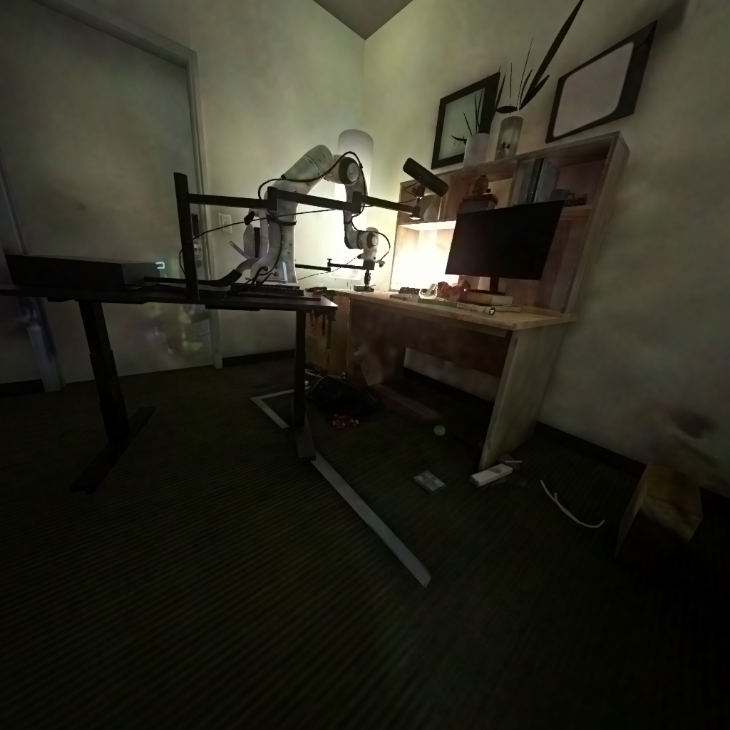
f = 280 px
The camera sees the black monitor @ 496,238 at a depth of one hundred thirty-nine centimetres.
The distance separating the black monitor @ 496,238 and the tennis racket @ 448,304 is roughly forty-three centimetres.
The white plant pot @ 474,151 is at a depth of one hundred sixty centimetres.
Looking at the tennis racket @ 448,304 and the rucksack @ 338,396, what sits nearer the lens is the tennis racket.
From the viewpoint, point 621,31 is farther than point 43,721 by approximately seventy-two centimetres.
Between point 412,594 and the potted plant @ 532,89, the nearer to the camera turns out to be point 412,594.
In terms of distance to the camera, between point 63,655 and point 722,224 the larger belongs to point 722,224.
